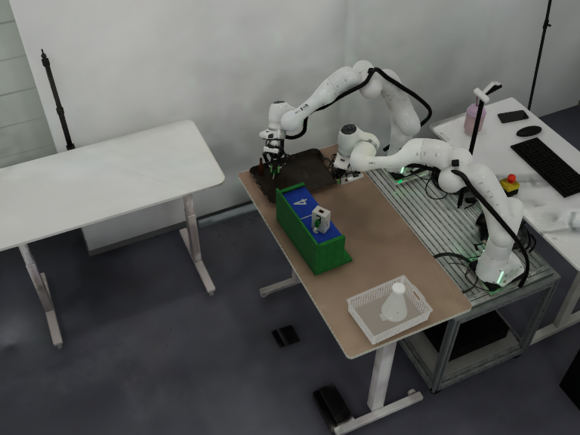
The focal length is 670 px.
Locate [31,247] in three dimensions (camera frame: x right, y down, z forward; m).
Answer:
(-1.639, 0.189, 4.247)

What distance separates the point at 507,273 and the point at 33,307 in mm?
2650

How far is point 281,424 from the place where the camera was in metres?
3.412

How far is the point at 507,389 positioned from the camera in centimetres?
355.9

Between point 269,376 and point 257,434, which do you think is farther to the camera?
point 269,376

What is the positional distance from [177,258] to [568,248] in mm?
2263

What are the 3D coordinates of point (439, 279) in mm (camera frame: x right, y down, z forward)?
(651, 269, 2927)

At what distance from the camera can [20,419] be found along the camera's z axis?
3426 millimetres

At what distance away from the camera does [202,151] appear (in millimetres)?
3519

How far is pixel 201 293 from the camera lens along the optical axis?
3997mm

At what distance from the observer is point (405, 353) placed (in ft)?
11.824

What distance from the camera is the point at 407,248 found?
120.04 inches

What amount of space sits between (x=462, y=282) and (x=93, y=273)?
223.7cm

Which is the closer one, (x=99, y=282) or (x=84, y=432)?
(x=84, y=432)

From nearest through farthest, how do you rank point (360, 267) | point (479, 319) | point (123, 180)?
point (360, 267) → point (123, 180) → point (479, 319)

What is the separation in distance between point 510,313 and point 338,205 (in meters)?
1.385

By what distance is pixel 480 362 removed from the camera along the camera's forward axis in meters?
3.522

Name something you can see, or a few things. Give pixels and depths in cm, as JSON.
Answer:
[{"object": "off-white rectangular block", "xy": [317, 214], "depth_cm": 282.5}, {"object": "keyboard", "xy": [568, 180], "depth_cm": 345.4}, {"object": "phone", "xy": [507, 118], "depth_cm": 382.4}, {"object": "rack", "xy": [326, 251], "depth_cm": 285.3}, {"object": "white conical flask", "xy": [399, 311], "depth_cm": 272.0}, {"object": "white plastic basket", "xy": [364, 316], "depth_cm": 278.3}]
